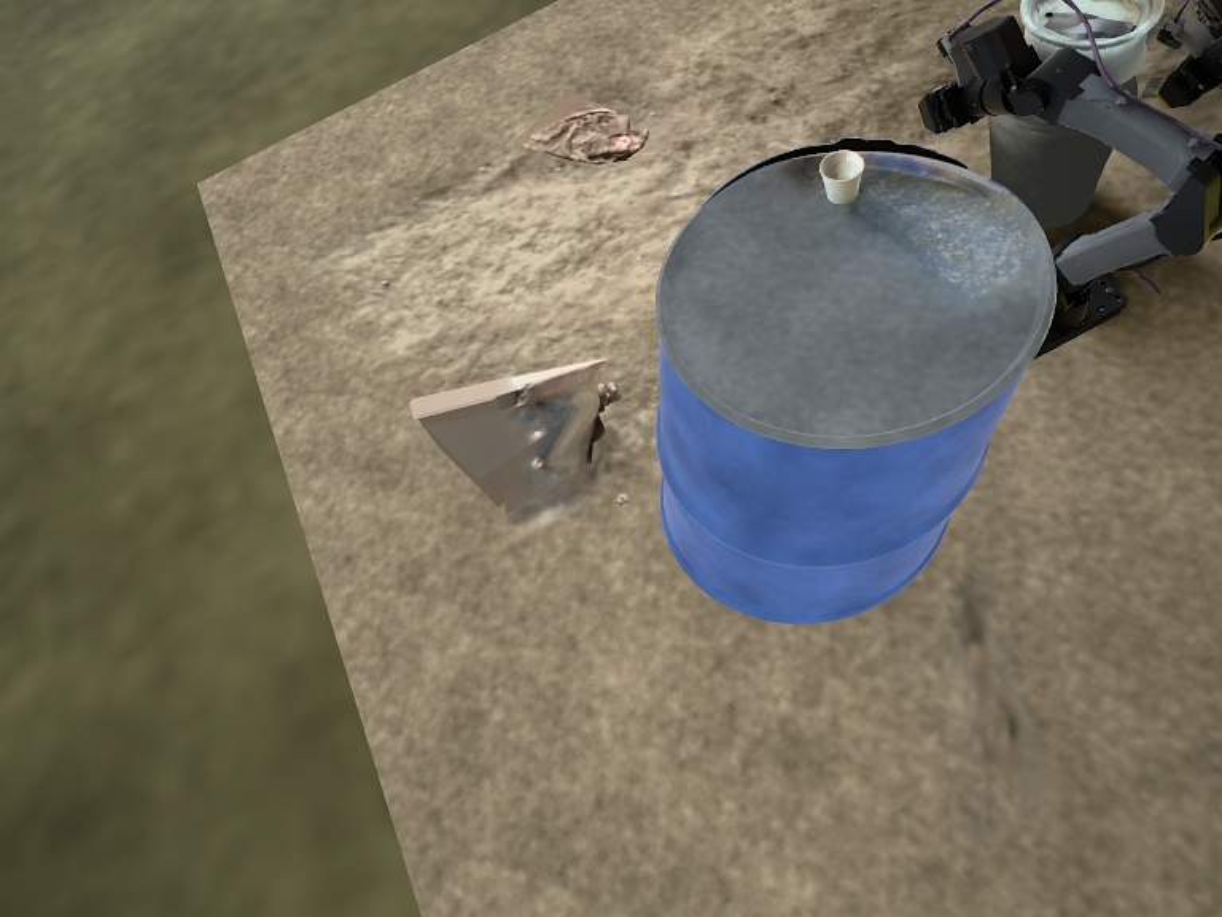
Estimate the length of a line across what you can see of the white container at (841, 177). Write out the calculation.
True size: about 6.2 cm
Edges: (841, 151), (841, 203)
Apparent size = 203 - 151 = 52 px
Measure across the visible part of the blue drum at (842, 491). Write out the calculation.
True size: about 39.7 cm
Edges: (662, 476), (962, 501)
Apparent size = sqrt((962 - 662)^2 + (501 - 476)^2) = 301 px
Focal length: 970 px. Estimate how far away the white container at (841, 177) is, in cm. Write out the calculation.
Distance = focal length * true size / apparent size = 970 * 6.2 / 52 = 115.7 cm
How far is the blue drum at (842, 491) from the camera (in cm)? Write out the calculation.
Distance = focal length * true size / apparent size = 970 * 39.7 / 301 = 127.9 cm
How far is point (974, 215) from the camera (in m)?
1.135
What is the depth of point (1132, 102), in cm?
119.9
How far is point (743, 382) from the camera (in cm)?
108.5
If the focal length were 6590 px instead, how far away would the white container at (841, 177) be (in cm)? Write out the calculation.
Distance = focal length * true size / apparent size = 6590 * 6.2 / 52 = 785.7 cm
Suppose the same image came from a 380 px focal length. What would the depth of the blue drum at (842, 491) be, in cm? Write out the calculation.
Distance = focal length * true size / apparent size = 380 * 39.7 / 301 = 50.1 cm
